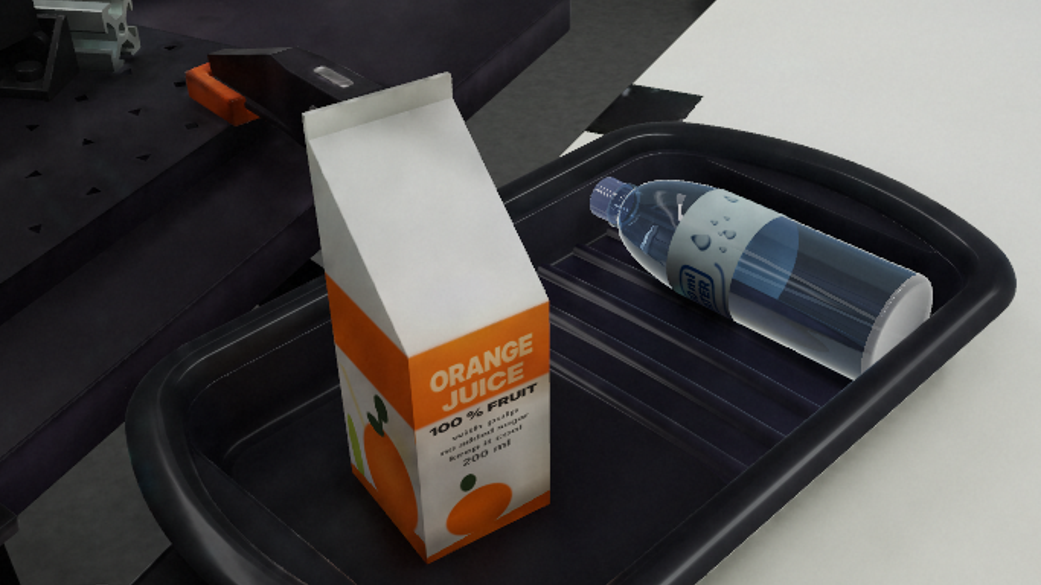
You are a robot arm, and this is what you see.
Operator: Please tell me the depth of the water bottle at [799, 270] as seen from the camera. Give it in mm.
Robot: 345 mm
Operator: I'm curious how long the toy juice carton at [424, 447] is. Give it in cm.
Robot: 11.4 cm
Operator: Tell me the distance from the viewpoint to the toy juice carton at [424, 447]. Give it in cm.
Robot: 27.5 cm
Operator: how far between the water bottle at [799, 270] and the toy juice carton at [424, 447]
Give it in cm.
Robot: 13.1 cm
